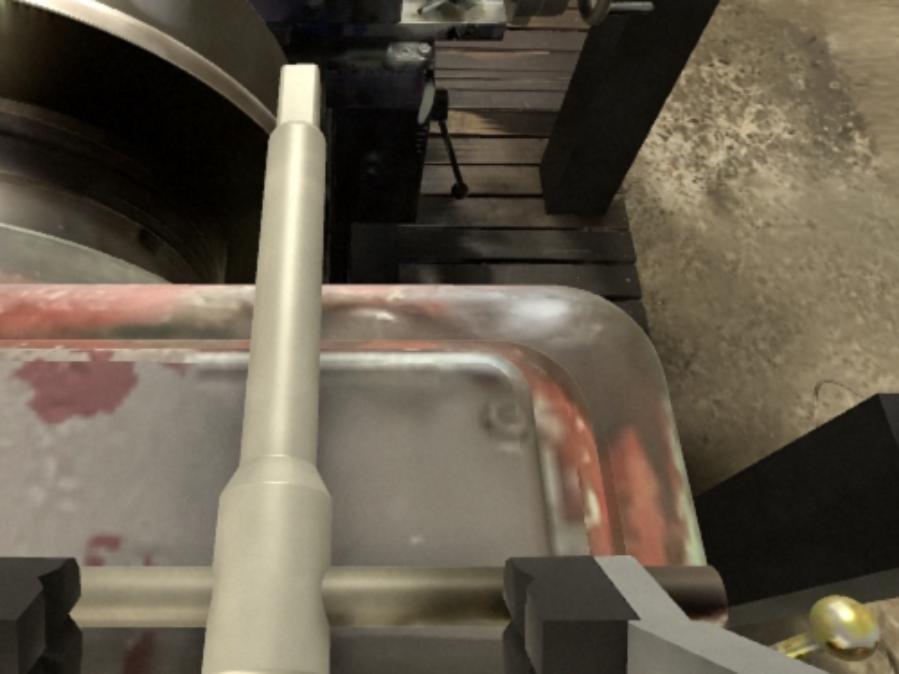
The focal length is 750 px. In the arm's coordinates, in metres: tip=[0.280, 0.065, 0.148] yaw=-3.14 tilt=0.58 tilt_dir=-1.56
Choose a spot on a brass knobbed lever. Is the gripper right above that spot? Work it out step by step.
Brass knobbed lever: pixel (835, 635)
Going straight down, the gripper lands at: (311, 640)
Gap right in the picture ≈ 0.219 m
Gap up in the picture ≈ 0.014 m
Picture right, in the arm's axes = (cos(yaw), sin(yaw)) = (cos(-3.14), sin(-3.14)) = (-1.000, -0.002)
Picture up, in the arm's axes = (-sin(yaw), cos(yaw)) = (0.002, -1.000)
Move = gap right × picture right + gap up × picture up = 0.219 × (-1.000, -0.002) + 0.014 × (0.002, -1.000) = (-0.219, -0.014) m
Goal = tip + move = (0.280, 0.065) + (-0.219, -0.014) = (0.061, 0.051) m
Distance to move = √((-0.219)² + (-0.014)²) = 0.219 m
Lined up (within 0.02 m)? 0.219 ≥ 0.02, so no
